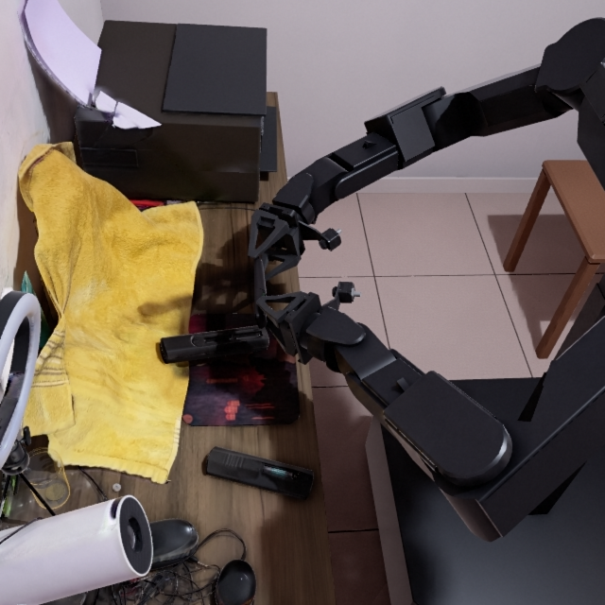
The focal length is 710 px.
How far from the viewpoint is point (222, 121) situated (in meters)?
1.335

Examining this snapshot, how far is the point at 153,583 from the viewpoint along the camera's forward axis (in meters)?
0.948

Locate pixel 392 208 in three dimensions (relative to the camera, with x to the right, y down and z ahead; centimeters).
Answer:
(33.7, -35.1, 264.1)

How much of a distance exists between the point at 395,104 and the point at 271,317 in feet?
5.157

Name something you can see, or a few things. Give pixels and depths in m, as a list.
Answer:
- black remote (247, 340): 1.203 m
- ring light (13, 316): 0.754 m
- white paper (77, 70): 1.358 m
- black printer (175, 92): 1.372 m
- yellow towel (114, 282): 1.249 m

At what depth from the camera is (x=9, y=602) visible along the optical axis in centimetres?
84.7

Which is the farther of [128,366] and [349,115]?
[349,115]

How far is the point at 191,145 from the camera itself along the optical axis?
1359 mm

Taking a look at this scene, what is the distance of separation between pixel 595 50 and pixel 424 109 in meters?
0.367

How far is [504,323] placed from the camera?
230.3 cm

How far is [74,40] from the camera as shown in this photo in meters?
1.399

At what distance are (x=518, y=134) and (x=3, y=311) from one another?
7.211 feet

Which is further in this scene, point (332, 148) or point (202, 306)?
point (332, 148)

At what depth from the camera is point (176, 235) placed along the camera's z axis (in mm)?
1343

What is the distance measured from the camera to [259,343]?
1211 millimetres

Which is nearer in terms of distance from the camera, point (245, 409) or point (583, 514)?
point (245, 409)

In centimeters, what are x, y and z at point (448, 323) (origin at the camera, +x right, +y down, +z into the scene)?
(47.1, 6.9, 228.6)

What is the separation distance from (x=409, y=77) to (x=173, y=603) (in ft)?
6.171
